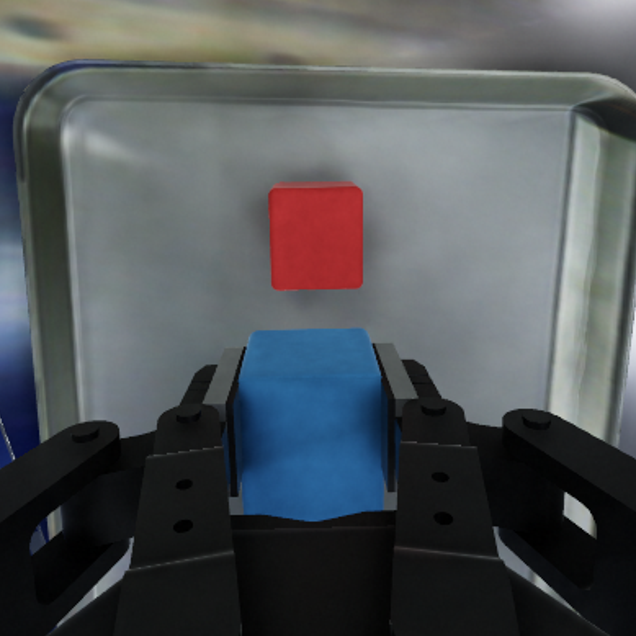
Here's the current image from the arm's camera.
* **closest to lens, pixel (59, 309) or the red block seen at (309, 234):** The red block seen at (309, 234).
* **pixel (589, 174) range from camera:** 238 millimeters.
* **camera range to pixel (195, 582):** 62 millimeters.
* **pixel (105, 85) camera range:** 215 millimeters.
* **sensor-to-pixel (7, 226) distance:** 242 millimeters.
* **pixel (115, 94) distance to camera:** 221 millimeters.
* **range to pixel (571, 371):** 268 millimeters.
